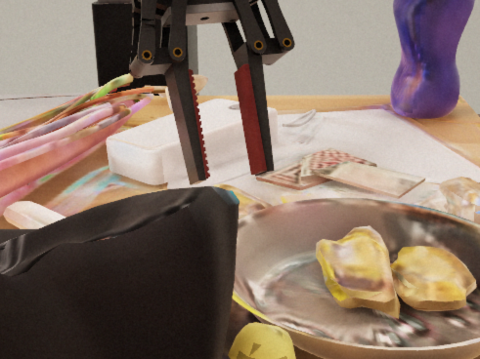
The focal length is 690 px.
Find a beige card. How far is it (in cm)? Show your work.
Location: (369, 181)
Edges: (320, 168), (413, 188)
Size in pixels = sqrt((413 - 320)^2 + (188 - 168)^2) = 95 px
Real size ≈ 6.3 cm
Distance = focal length * real size / size in pixels = 690 * 6.3 / 95 = 45.8 cm
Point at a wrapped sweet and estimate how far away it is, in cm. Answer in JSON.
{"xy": [451, 277], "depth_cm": 32.1}
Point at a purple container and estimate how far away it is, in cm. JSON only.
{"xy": [438, 36], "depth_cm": 59.9}
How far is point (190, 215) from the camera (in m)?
0.212
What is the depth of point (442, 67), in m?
0.614
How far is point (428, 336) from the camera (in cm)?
30.2
